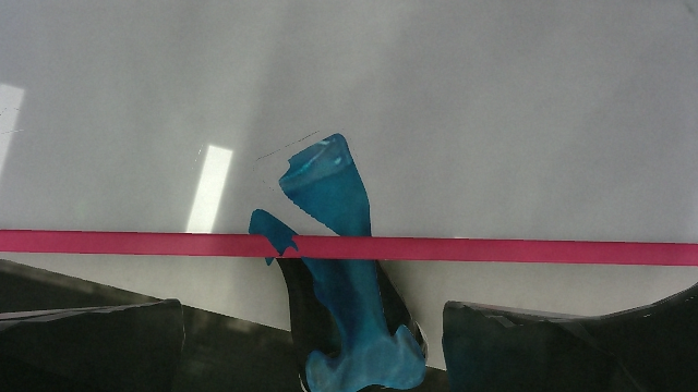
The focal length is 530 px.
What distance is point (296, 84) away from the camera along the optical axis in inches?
5.45

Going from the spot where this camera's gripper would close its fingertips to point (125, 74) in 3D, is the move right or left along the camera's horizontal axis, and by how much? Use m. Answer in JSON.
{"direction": "left", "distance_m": 0.049}

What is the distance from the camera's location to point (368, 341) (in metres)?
0.14

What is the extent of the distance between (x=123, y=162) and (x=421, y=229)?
0.08 m

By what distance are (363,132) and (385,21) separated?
0.096 ft

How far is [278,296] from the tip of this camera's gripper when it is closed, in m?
0.04

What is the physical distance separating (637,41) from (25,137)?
160 mm

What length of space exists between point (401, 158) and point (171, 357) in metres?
0.07

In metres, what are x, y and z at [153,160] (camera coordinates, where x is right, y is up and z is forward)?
(-0.051, 0.009, 0.139)

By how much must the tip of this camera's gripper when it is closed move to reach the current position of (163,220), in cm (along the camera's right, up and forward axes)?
(-3.9, 1.5, 1.8)

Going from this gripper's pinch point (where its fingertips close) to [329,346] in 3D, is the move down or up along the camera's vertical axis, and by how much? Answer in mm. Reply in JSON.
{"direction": "down", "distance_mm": 20}

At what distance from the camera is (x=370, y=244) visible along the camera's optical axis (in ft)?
0.45

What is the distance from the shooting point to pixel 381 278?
14.2 centimetres

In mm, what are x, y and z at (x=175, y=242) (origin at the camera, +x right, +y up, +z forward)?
(-45, -12, 137)

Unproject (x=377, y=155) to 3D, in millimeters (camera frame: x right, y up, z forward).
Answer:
(7, 11, 138)

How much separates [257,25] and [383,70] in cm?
3.4

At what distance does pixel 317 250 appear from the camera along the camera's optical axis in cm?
13.7

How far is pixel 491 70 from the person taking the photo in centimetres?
13.8

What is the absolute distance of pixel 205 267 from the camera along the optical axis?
0.515ft

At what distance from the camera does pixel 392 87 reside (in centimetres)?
13.8

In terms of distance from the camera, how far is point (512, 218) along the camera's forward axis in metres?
0.14
